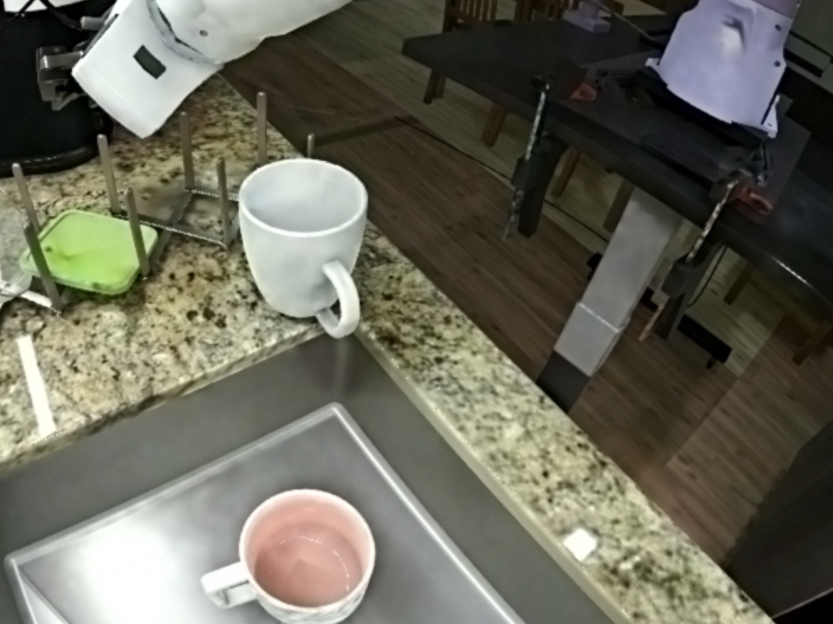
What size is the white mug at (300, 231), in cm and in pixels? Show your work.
Real size ~ 12.4 cm
Endpoints: (294, 315), (306, 159)
Size in the image = sqrt((306 - 294)**2 + (315 - 159)**2) = 156 px
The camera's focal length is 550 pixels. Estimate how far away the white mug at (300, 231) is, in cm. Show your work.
Depth = focal length * real size / size in the image = 550 * 12.4 / 156 = 43.7 cm
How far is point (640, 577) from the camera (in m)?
0.323
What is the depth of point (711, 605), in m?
0.307
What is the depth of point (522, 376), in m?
0.442
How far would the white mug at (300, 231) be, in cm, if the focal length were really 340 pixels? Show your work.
Depth = focal length * real size / size in the image = 340 * 12.4 / 156 = 27.0 cm
